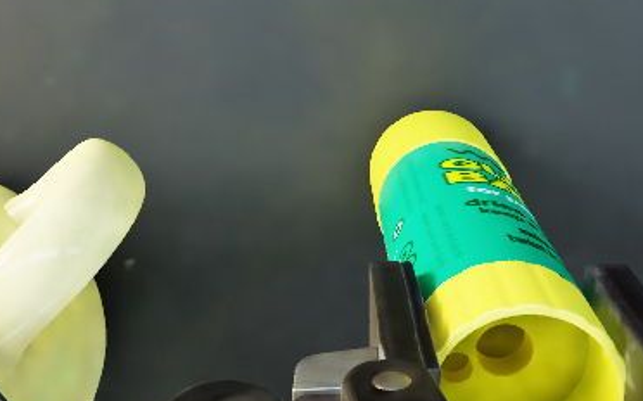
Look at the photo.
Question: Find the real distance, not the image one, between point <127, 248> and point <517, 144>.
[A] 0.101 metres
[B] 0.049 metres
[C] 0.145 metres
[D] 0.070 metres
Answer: A

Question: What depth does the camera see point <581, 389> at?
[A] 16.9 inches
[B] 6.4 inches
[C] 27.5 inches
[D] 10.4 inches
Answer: B

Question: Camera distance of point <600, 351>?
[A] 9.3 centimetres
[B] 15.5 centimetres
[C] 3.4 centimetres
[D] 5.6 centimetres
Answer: B

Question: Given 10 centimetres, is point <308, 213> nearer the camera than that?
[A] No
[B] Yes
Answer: A

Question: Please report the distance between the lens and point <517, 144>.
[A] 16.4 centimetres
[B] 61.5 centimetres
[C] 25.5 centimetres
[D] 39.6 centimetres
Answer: C

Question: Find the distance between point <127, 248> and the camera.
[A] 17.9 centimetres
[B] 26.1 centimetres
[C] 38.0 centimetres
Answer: B

